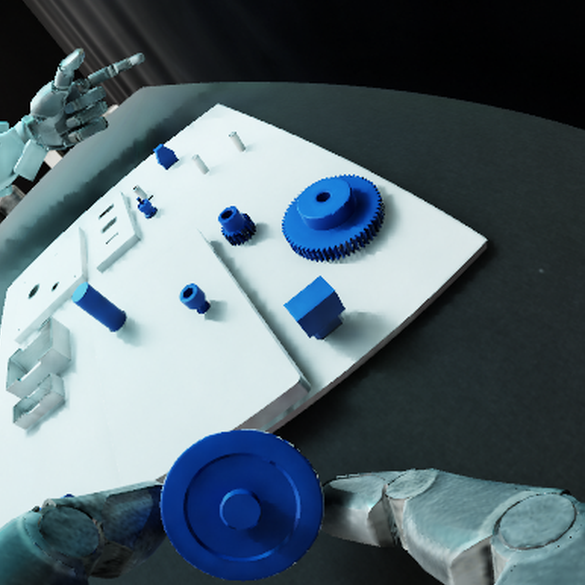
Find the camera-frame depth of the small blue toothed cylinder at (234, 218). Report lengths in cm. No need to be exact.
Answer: 23 cm.
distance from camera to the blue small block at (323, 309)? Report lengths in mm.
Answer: 163 mm.
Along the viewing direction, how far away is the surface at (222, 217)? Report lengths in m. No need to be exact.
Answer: 0.24 m.
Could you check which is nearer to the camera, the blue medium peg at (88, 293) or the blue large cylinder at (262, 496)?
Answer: The blue large cylinder.
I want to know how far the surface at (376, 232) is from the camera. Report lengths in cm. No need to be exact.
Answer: 20 cm.
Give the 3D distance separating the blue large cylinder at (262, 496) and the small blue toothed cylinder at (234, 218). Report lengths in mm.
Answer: 189 mm.
